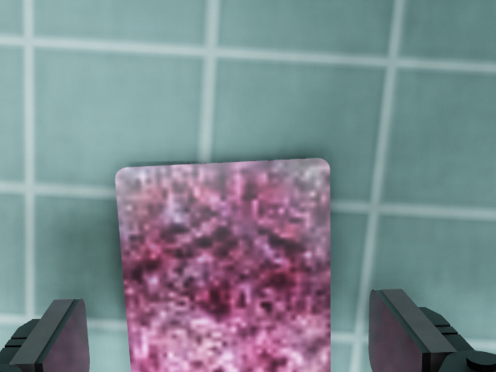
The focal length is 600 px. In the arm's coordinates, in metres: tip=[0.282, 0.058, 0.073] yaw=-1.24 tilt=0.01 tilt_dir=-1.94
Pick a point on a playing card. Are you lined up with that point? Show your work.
Playing card: at (201, 349)
Spot straight below the gripper: (225, 307)
Offset right in the image ~ -0.007 m
Offset up in the image ~ -0.012 m
Image right, in the arm's axes = (cos(yaw), sin(yaw)) = (cos(-1.24), sin(-1.24)) = (0.325, -0.946)
Image up, in the arm's axes = (-sin(yaw), cos(yaw)) = (0.946, 0.325)
Move = offset right * image right + offset up * image up = -0.007 * (0.325, -0.946) + (-0.012) * (0.946, 0.325) = (-0.014, 0.003) m
Goal = tip + move = (0.282, 0.058) + (-0.014, 0.003) = (0.268, 0.061) m
Length of the move = sqrt((-0.014)**2 + 0.003**2) = 0.014 m
Lined up (within 0.02 m)? 0.014 < 0.02, so yes
